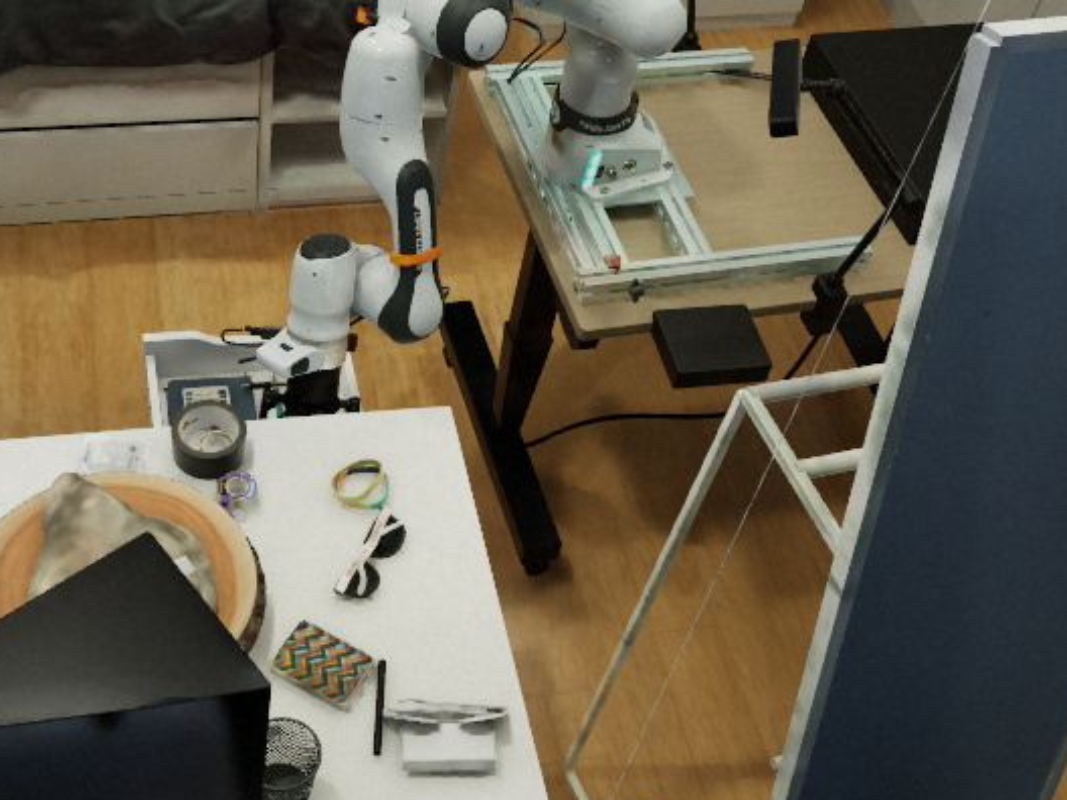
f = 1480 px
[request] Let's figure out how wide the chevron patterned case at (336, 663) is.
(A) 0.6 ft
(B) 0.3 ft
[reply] B
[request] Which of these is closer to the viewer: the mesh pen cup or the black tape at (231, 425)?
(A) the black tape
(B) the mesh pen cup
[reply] B
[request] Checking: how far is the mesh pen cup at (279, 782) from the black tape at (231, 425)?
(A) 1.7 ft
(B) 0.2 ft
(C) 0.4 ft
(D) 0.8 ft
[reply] A
